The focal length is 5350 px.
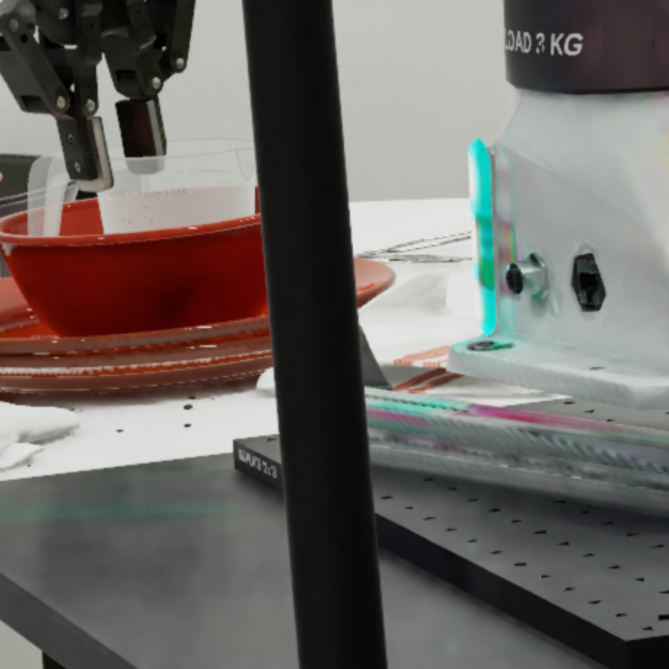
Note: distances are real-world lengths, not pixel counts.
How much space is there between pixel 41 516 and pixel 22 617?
0.456 feet

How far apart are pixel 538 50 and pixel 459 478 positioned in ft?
0.540

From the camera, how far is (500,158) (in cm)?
200.9

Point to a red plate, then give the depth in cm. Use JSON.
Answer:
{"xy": [142, 370], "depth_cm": 258.3}

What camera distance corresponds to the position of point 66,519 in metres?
2.069

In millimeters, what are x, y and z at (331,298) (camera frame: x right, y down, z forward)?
(-1, -10, 1542)

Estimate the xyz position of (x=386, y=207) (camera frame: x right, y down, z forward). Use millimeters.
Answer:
(32, -76, 3220)

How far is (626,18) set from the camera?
196.5 cm

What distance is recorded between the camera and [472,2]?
11.931 feet

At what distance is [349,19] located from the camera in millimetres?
3595

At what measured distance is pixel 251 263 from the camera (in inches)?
103.59

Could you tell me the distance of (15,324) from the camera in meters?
2.749

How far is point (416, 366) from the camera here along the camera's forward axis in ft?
8.459

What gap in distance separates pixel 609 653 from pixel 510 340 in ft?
0.985

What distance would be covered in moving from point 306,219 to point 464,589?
366mm
